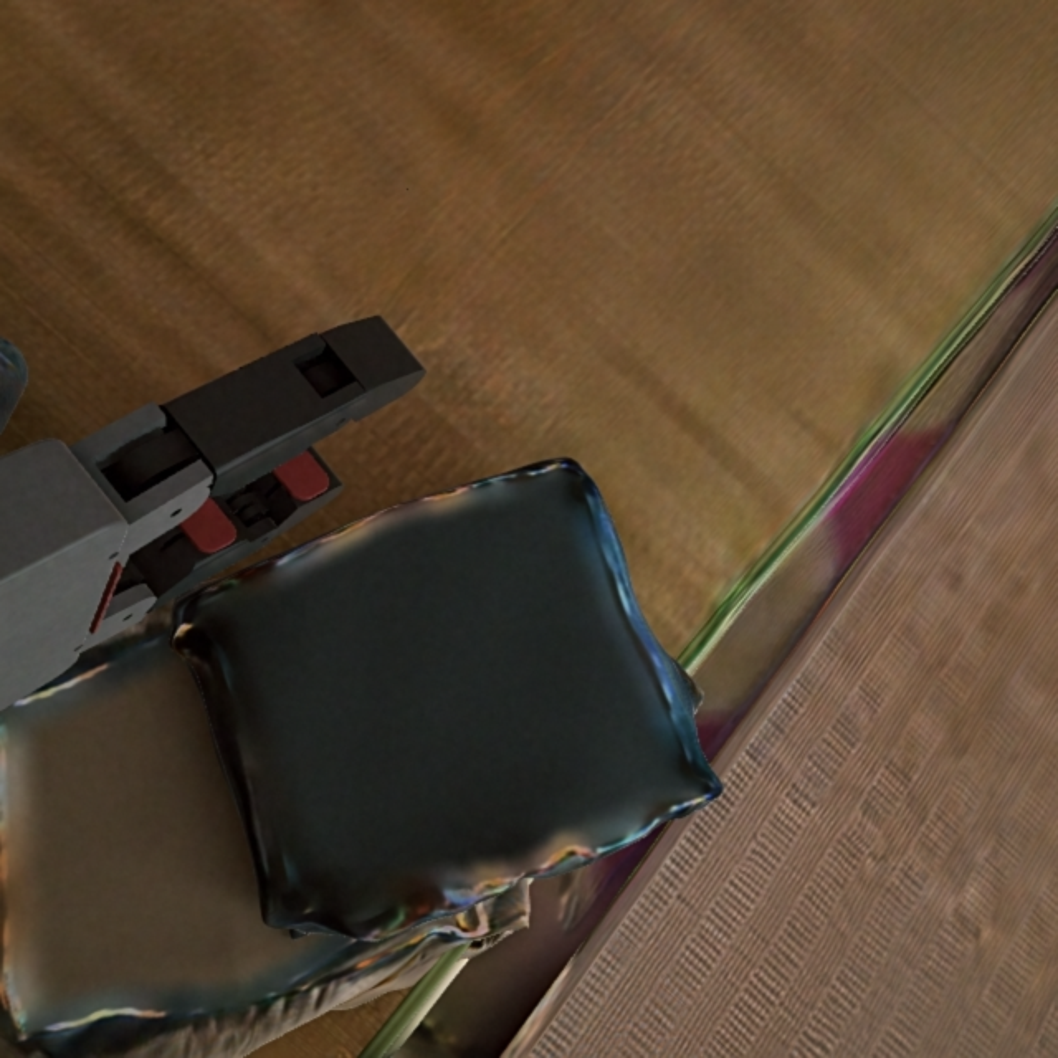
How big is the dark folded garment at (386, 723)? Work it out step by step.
Physical size ≈ 28.9 cm
Edge pixels: (226, 784), (649, 625)
Apparent size = √((649 - 226)² + (784 - 625)²) = 452 px
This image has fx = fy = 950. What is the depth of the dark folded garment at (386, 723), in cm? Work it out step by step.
Depth = focal length × physical size / apparent size = 950 × 28.9 / 452 = 60.7 cm
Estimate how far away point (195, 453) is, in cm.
41.0
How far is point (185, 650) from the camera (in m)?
0.572
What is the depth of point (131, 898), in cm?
56.7
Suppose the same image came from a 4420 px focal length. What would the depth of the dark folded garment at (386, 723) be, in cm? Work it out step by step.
Depth = focal length × physical size / apparent size = 4420 × 28.9 / 452 = 282.6 cm
